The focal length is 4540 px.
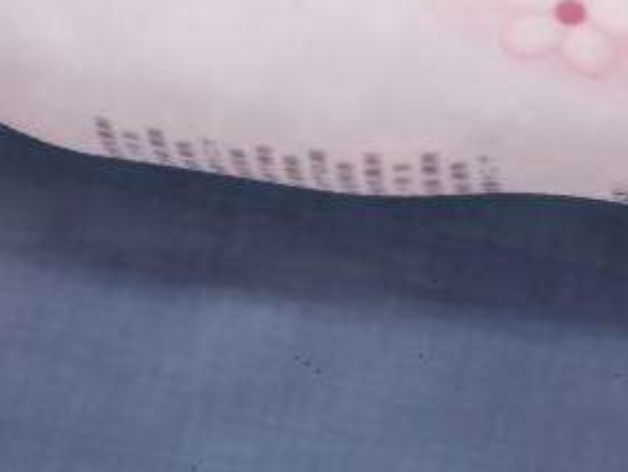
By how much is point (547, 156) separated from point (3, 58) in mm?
75

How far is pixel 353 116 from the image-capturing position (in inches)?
23.78

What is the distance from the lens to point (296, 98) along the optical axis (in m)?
0.603

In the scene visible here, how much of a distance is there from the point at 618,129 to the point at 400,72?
3.0 centimetres

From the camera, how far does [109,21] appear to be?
1.982 ft

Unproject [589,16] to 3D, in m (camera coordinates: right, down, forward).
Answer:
(0.036, -0.029, 0.593)

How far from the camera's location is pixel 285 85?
603mm

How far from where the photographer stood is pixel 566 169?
60.7 cm

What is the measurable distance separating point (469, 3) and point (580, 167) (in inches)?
1.12

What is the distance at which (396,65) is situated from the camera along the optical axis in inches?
23.58

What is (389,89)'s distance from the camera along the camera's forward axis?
601 mm

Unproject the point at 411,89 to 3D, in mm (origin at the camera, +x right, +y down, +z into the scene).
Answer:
(13, -19, 601)

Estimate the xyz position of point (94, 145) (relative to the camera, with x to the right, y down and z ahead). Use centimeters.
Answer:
(-3.0, -1.2, 62.3)

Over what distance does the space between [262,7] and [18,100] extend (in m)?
0.040

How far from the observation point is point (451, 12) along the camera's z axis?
595mm

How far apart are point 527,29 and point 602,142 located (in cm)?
1.9

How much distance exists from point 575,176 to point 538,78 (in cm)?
1.8

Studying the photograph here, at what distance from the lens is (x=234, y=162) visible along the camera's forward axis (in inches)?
24.29
